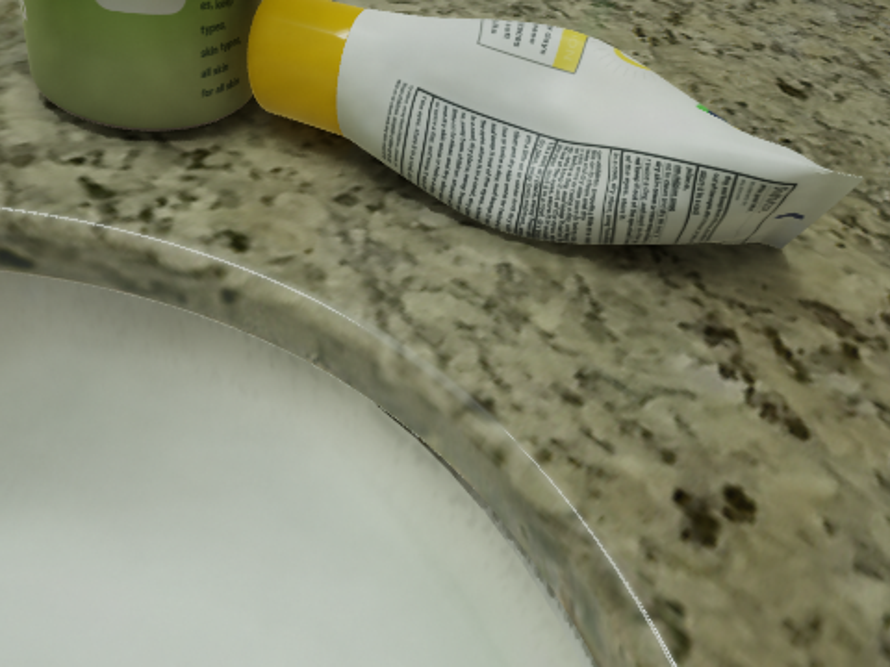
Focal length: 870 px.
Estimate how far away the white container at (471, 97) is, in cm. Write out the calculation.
Real span ≈ 13.1 cm
Edge pixels: (348, 35), (770, 246)
Span in the image = sqrt((770 - 348)^2 + (246 - 35)^2) = 472 px
Depth = focal length * real span / span in the image = 870 * 13.1 / 472 = 24.1 cm
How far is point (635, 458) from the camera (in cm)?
18.8
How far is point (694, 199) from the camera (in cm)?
21.2
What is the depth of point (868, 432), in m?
0.203
